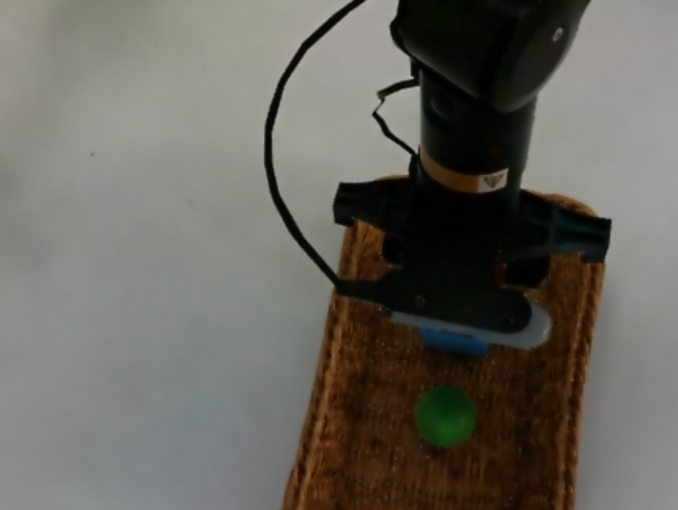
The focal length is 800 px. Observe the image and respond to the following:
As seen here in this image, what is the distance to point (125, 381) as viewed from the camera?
2.181ft

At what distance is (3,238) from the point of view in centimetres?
73.1

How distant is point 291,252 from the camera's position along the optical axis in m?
0.687

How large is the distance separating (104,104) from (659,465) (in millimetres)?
580

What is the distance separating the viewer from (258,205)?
2.321 feet

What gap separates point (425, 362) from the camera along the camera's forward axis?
2.022 ft

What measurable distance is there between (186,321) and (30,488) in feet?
0.597

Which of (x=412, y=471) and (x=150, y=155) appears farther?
(x=150, y=155)

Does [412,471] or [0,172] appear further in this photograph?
[0,172]

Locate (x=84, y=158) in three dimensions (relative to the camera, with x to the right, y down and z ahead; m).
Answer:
(-0.238, -0.090, 0.750)

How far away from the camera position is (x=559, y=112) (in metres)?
0.701

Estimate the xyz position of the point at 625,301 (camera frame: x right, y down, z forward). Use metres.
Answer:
(0.228, 0.037, 0.632)

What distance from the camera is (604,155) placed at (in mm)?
680

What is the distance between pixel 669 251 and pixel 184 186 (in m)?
0.419

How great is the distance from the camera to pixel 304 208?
0.700 m

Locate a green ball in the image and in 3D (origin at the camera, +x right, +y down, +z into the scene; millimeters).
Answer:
(452, 411), at (80, 110, 556)

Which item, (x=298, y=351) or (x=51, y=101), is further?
(x=51, y=101)

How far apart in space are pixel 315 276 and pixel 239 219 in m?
0.088
